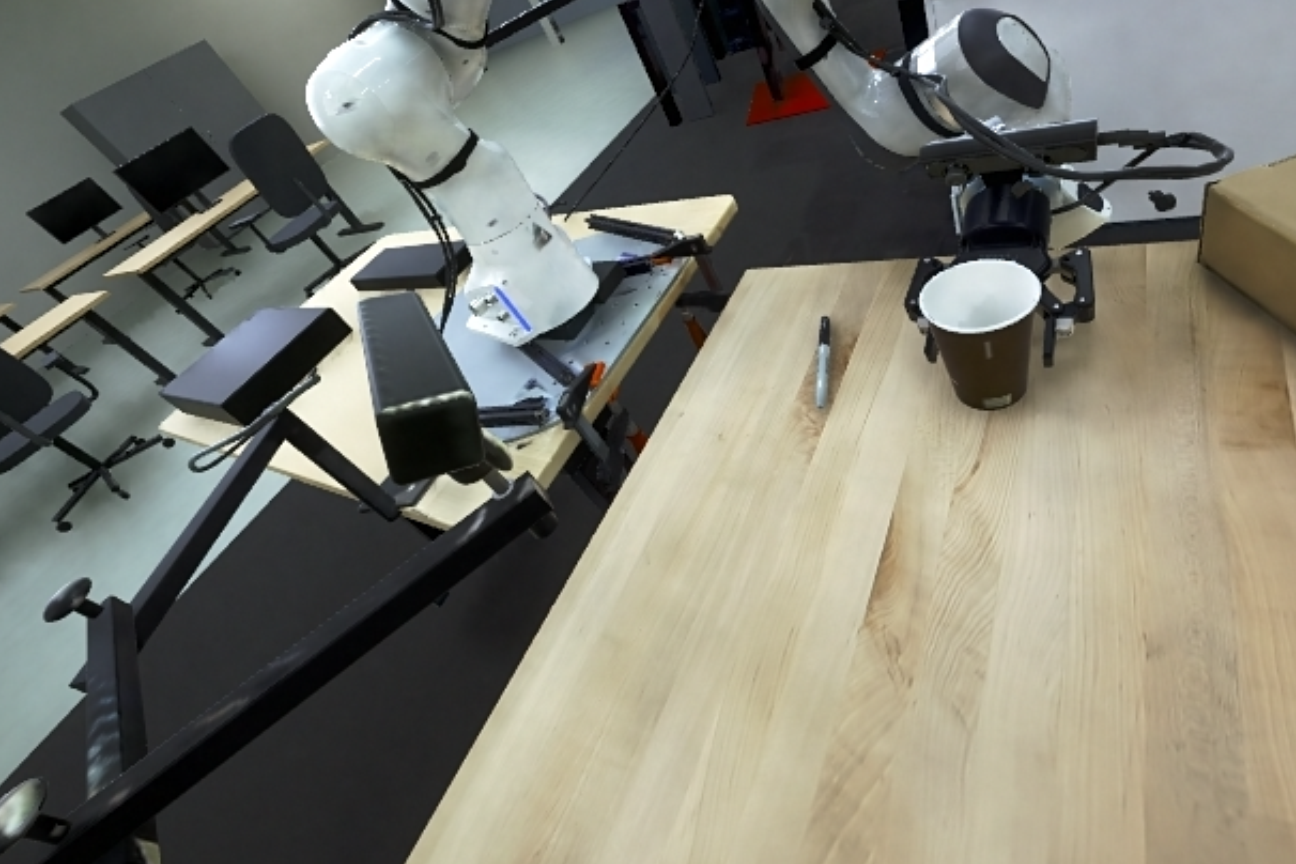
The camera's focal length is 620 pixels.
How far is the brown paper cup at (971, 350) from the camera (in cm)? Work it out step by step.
Actual size ≈ 12.6 cm
Edge pixels: (964, 403), (985, 258)
Apparent size = √((985 − 964)² + (403 − 258)²) = 147 px
Depth = focal length × actual size / apparent size = 620 × 12.6 / 147 = 53.1 cm
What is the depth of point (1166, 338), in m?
0.527
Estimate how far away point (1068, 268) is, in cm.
52.7
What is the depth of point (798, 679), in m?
0.448
